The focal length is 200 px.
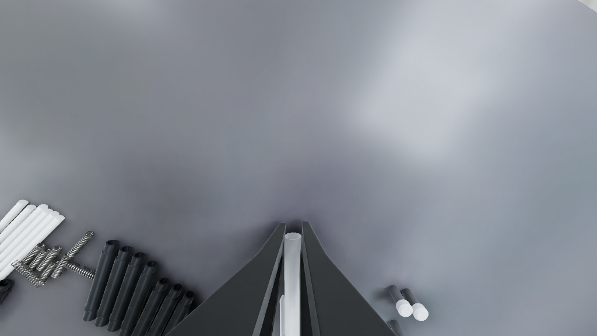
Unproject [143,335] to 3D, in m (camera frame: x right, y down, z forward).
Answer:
(-0.094, 0.101, 0.119)

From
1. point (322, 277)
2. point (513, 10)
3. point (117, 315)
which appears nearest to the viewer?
point (322, 277)

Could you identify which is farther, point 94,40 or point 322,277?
point 94,40

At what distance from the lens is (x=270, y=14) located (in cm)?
10.2

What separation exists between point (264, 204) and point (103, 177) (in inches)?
3.79

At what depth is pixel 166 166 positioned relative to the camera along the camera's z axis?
113 millimetres

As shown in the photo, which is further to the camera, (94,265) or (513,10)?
(94,265)

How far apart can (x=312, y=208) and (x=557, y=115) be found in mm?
134

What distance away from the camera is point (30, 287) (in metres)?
0.127

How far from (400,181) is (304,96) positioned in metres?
0.070

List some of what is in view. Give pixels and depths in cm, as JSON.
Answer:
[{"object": "refill", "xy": [33, 227], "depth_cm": 11.8}, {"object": "tube", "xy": [171, 301], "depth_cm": 11.5}]

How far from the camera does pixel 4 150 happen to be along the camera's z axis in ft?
0.385

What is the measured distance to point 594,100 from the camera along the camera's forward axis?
9.9 cm

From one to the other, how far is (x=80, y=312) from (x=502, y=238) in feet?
0.847

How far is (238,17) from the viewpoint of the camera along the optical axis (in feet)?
0.337

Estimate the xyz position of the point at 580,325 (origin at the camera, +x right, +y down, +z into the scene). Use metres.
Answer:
(0.159, 0.089, 0.112)

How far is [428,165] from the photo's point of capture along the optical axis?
4.18 inches

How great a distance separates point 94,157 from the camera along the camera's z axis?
115 mm
